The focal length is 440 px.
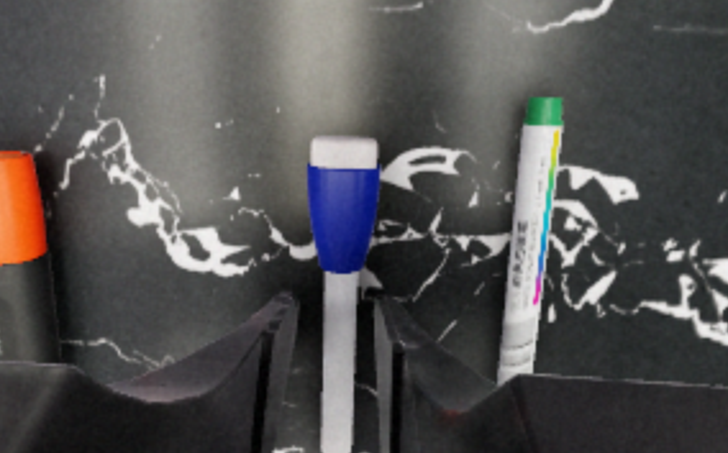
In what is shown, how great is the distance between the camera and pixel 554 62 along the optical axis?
0.13 m

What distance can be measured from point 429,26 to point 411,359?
3.58 inches

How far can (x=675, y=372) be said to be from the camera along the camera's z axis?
6.24 inches

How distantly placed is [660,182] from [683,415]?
0.415 ft

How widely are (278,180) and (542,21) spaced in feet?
0.30

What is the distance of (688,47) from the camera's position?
126 millimetres

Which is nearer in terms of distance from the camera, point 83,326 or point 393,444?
point 393,444

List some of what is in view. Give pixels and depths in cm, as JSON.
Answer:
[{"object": "white pen", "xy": [516, 323], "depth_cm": 14.2}, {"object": "white marker", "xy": [344, 293], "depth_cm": 13.8}, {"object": "black highlighter pen", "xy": [11, 305], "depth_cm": 13.7}]

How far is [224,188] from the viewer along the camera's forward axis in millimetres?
140

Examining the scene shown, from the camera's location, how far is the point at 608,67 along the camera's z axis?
0.13 m

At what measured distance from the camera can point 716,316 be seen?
0.15m

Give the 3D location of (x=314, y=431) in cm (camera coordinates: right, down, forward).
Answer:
(-1.9, 7.2, 16.8)

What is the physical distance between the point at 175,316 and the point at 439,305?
0.09 metres

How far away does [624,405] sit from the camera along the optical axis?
0.04m

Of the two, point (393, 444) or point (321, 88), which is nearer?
point (393, 444)

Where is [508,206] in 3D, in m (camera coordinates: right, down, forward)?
(0.045, -0.008, 0.141)

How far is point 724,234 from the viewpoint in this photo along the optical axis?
143mm
